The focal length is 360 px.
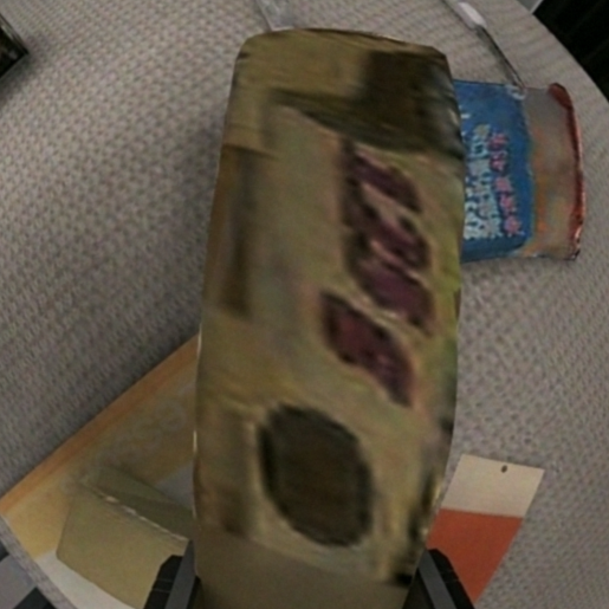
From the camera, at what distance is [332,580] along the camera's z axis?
0.07m

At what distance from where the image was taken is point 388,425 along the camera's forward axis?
0.245 ft

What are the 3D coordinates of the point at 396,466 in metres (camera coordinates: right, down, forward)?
(0.021, 0.036, 0.074)

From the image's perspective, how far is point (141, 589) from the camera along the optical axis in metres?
0.13

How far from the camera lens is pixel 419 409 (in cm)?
7.4

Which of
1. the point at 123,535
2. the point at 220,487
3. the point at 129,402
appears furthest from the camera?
the point at 129,402

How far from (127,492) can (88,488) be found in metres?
0.02

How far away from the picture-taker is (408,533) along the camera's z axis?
0.07 metres

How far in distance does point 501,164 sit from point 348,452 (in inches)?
6.68

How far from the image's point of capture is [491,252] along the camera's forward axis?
177 mm

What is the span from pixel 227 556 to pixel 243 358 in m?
0.05

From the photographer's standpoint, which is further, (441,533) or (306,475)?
(441,533)

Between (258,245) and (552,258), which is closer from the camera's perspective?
(258,245)

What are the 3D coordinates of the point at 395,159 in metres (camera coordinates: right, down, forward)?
(0.022, -0.034, 0.079)

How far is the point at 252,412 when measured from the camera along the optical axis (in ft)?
0.24

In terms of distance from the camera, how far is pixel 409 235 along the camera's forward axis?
7.8 centimetres

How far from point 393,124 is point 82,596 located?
0.31 meters
